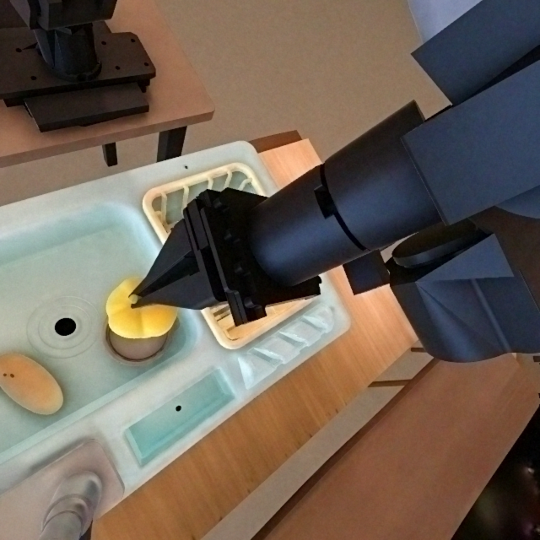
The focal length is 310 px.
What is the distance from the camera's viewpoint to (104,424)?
0.833 feet

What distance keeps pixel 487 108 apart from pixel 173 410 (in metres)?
0.327

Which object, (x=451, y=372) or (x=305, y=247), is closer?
(x=305, y=247)

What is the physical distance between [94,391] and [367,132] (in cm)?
32.5

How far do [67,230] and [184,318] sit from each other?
0.463 ft

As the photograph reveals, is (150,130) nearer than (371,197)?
No

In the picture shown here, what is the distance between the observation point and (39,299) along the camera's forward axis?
0.309 metres

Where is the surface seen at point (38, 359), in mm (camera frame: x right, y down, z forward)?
(-219, 85, 296)

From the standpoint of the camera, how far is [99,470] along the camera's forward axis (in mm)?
239

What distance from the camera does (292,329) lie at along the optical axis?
0.323 meters

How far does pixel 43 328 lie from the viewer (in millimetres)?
306

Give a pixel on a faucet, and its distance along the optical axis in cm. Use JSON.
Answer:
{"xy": [74, 503], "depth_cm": 19.1}

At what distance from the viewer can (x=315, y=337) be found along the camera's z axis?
33.4 cm

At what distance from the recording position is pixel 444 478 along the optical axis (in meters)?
0.346

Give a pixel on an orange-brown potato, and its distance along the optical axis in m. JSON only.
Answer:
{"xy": [21, 372], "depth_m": 0.266}

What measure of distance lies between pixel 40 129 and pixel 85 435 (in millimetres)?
361

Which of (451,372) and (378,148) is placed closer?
(378,148)

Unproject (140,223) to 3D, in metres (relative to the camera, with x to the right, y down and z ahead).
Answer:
(-0.130, -0.047, 0.315)

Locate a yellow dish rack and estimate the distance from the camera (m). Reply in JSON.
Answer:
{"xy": [156, 218], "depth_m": 0.307}

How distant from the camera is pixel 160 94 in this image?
18.87 inches
